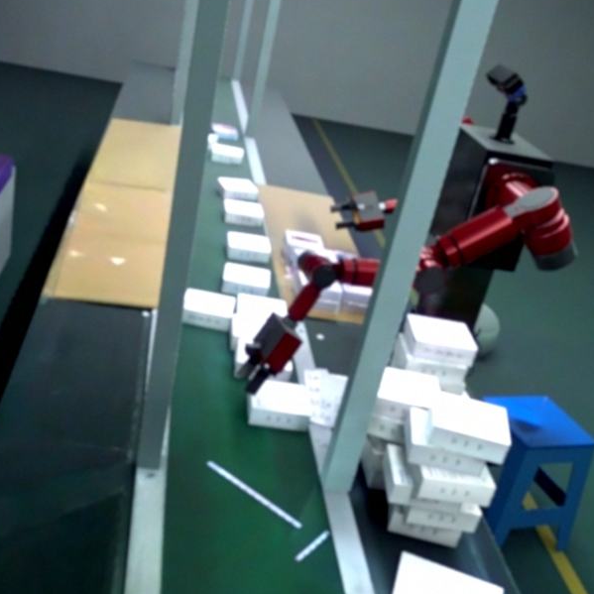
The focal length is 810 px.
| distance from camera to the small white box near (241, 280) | 2.33m |
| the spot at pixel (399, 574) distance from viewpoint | 1.41m |
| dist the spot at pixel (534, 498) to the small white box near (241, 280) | 1.53m |
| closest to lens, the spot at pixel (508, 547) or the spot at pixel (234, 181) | the spot at pixel (508, 547) |
